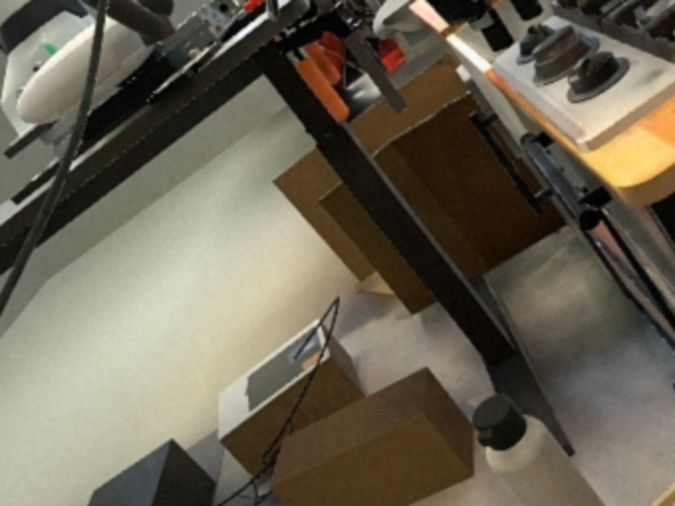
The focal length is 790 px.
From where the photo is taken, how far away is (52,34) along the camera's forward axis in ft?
3.58

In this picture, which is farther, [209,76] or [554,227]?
[554,227]

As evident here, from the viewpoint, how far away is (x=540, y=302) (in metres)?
1.48

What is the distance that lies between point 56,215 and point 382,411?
601 millimetres

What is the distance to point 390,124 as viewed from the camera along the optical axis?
193.8 cm

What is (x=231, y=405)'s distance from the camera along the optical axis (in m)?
1.70

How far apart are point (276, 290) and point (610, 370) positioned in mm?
1448

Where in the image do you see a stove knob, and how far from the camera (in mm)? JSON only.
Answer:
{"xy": [592, 66], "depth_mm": 525}

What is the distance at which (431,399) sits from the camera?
1.22 meters

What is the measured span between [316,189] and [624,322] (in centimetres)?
94.2

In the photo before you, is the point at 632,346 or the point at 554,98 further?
the point at 632,346

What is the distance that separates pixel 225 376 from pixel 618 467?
135.7 centimetres

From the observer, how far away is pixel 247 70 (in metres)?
1.19

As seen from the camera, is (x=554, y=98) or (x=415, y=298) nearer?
(x=554, y=98)

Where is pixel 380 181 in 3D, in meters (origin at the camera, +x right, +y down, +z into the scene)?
(0.066, -0.111, 1.210)

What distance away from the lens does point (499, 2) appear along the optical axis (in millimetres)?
1072

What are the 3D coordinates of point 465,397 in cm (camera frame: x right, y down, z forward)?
(22.7, 25.5, 139.7)

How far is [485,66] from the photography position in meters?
0.85
